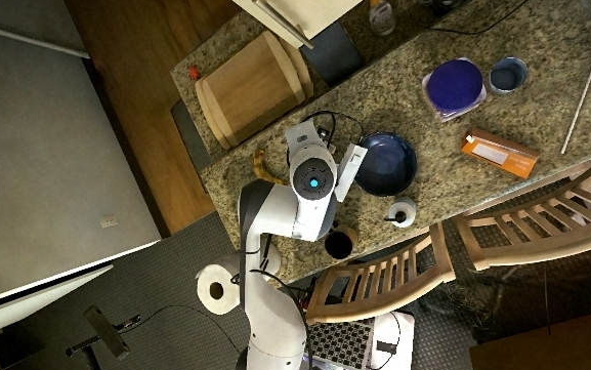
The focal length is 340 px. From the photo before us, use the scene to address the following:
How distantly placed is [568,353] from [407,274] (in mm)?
719

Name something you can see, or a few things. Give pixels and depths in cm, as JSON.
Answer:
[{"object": "wooden cutting board", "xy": [262, 82], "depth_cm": 121.2}, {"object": "orange packet", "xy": [501, 152], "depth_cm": 86.2}, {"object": "wooden chair", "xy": [588, 236], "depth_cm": 79.8}]

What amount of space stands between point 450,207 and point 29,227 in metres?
2.022

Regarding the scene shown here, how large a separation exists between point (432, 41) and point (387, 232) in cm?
55.4

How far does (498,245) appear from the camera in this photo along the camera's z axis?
1.795 meters

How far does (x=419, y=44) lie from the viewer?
3.092ft

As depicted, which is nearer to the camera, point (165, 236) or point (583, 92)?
point (583, 92)

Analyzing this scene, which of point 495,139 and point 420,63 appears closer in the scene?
point 495,139

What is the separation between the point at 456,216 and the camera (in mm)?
1198

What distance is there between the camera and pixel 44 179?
196.0cm

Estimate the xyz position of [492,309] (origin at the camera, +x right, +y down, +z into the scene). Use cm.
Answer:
(105.2, 66.2, 183.6)

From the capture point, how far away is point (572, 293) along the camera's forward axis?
170.0 cm

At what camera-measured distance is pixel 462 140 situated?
92.8 cm

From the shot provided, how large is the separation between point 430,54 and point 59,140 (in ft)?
7.372

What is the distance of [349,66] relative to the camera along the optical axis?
1037 mm

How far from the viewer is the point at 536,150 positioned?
0.870 m

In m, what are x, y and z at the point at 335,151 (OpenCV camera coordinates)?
(0.125, -0.106, 1.058)

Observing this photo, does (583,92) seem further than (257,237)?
Yes
